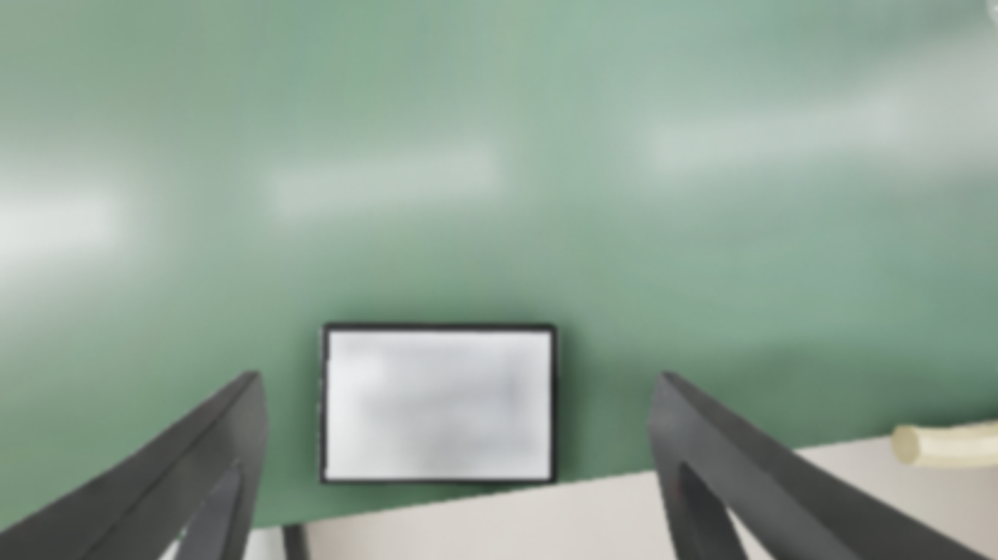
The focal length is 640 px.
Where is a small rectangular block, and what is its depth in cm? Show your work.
Pixel: (417, 416)
Opposite edges: (319, 403), (557, 403)
Apparent span = 557 - 319 = 238 px
Physical span ≈ 5.1 cm
Distance = focal length · physical span / apparent span = 640 · 5.1 / 238 = 13.7 cm
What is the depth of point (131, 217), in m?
0.143
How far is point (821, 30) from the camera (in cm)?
14.9
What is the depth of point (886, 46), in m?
0.149
